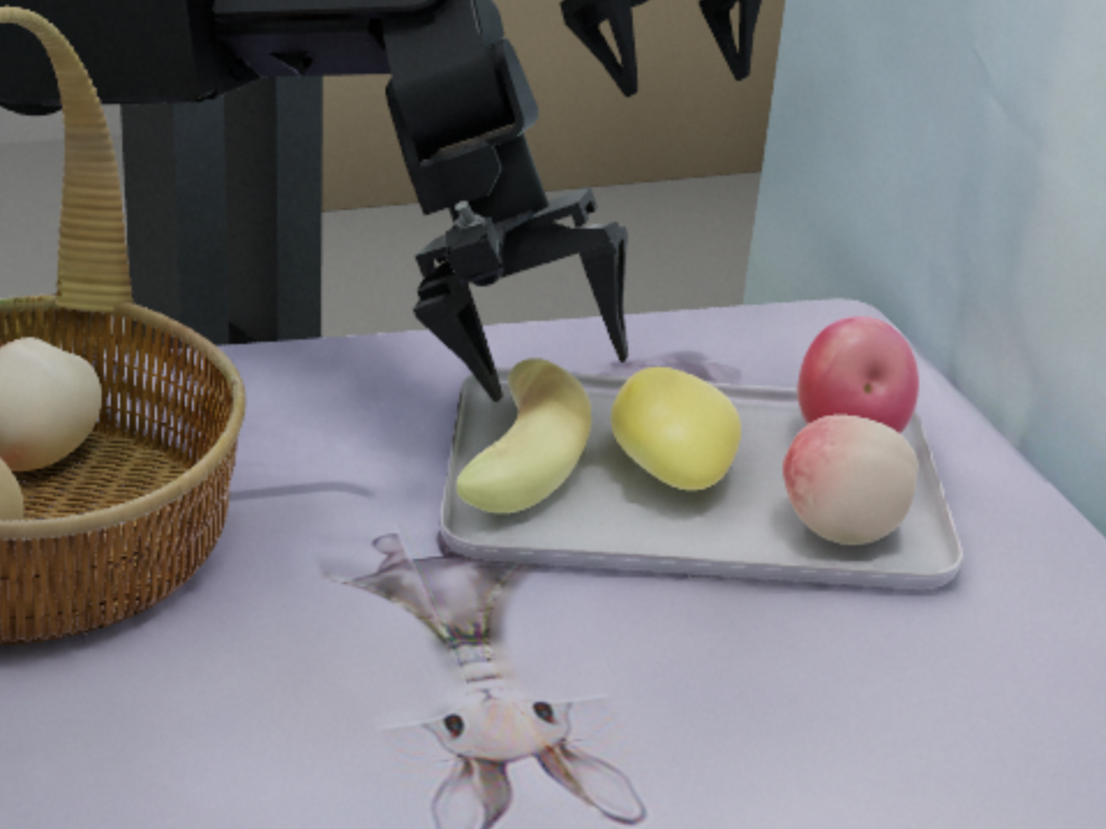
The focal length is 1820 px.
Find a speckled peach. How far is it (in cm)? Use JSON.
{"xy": [846, 490], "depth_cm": 102.6}
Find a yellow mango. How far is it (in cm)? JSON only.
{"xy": [652, 416], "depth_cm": 107.1}
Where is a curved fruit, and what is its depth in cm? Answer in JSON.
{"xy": [504, 469], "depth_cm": 103.6}
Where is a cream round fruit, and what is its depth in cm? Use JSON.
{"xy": [24, 391], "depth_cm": 101.8}
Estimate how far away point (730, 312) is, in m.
1.337
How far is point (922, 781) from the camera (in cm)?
88.7
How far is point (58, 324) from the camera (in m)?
1.086
